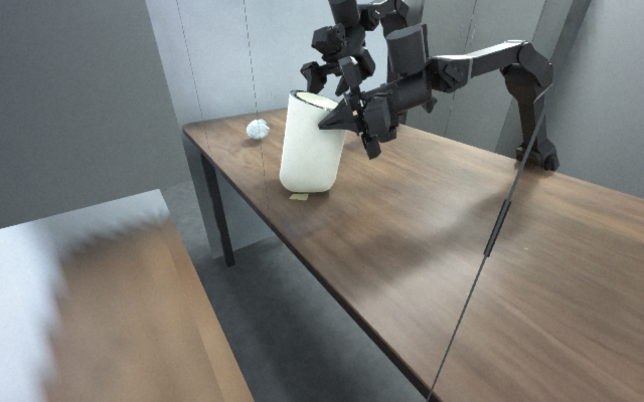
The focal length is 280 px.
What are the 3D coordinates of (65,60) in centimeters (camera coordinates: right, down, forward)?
(-145.6, -79.8, 161.4)

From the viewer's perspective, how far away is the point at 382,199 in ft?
2.104

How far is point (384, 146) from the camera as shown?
0.928 m

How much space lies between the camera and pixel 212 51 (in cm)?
109.6

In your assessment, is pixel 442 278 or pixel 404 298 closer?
pixel 404 298

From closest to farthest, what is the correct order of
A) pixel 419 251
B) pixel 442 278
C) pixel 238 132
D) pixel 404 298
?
1. pixel 404 298
2. pixel 442 278
3. pixel 419 251
4. pixel 238 132

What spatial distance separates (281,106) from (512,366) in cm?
129.2

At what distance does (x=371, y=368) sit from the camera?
104.5 cm

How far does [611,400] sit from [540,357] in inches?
2.48

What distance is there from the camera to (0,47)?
1.458m

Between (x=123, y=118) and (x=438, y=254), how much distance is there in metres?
2.159

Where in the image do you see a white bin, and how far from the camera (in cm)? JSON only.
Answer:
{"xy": [315, 155], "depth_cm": 60.0}

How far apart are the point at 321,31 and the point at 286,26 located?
74.2cm

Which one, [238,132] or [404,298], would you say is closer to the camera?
[404,298]

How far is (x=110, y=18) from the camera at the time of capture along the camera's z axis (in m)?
1.644

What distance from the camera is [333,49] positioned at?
625 mm

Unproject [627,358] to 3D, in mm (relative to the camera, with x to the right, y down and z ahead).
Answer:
(359, 185, 334)

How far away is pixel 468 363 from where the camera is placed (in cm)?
32.9

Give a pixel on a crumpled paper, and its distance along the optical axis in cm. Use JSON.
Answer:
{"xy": [263, 127], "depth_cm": 92.3}
